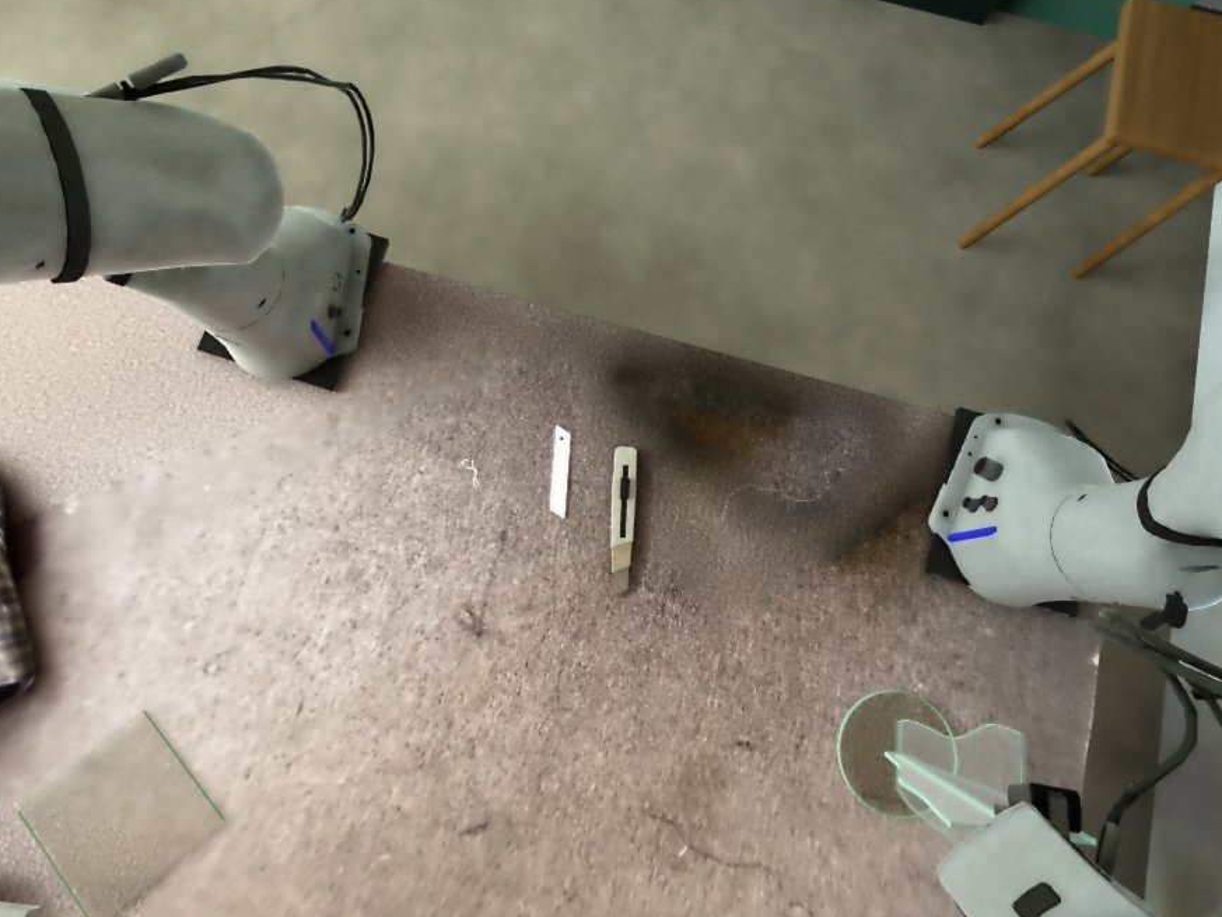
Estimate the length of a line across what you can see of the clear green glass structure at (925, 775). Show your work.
Physical size: about 11.0 cm
Edges: (911, 818), (944, 720)
Size in the image = sqrt((944 - 911)^2 + (818 - 720)^2) = 103 px
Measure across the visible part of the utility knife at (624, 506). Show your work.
Physical size: about 16.5 cm
Edges: (624, 446), (624, 590)
Size in the image = 590 - 446 = 144 px
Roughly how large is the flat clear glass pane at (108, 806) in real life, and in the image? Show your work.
Physical size: about 14.8 cm
Edges: (75, 765), (162, 873)
Size in the image = sqrt((162 - 75)^2 + (873 - 765)^2) = 139 px
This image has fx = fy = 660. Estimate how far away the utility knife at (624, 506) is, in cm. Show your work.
Distance from the camera = focal length * physical size / size in the image = 660 * 16.5 / 144 = 75.6 cm
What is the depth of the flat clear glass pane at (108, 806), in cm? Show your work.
Distance from the camera = focal length * physical size / size in the image = 660 * 14.8 / 139 = 70.3 cm
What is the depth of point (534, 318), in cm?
81.3
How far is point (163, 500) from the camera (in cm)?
76.6
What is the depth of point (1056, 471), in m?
0.68
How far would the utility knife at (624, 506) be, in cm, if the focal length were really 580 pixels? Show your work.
Distance from the camera = focal length * physical size / size in the image = 580 * 16.5 / 144 = 66.5 cm
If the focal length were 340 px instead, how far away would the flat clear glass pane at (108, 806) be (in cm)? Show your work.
Distance from the camera = focal length * physical size / size in the image = 340 * 14.8 / 139 = 36.2 cm
